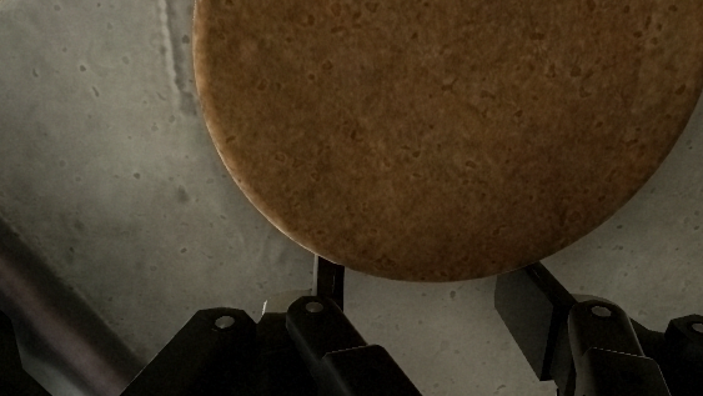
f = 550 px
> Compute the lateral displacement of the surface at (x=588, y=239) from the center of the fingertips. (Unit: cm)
right 5.5
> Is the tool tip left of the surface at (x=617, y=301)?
yes
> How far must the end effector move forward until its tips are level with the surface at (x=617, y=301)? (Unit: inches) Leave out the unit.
0.4
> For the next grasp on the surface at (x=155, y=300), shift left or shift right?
left
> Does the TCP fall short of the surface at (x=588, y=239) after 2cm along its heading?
no
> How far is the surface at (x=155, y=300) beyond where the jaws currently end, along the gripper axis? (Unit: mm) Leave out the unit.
11
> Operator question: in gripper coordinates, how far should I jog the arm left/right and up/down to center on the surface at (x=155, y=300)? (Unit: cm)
left 8.4, down 1.6
